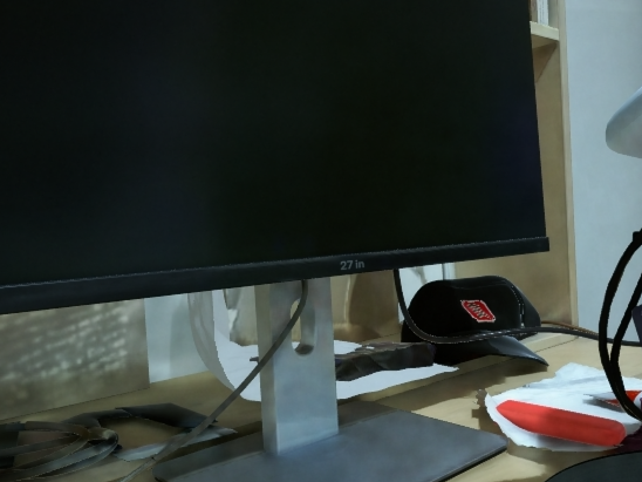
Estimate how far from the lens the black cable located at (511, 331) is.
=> 25.9 inches
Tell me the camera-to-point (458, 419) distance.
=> 24.7 inches
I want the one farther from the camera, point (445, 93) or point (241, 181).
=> point (445, 93)
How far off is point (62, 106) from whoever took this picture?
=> 15.2 inches
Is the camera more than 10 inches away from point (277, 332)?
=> yes
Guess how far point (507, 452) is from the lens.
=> 20.9 inches
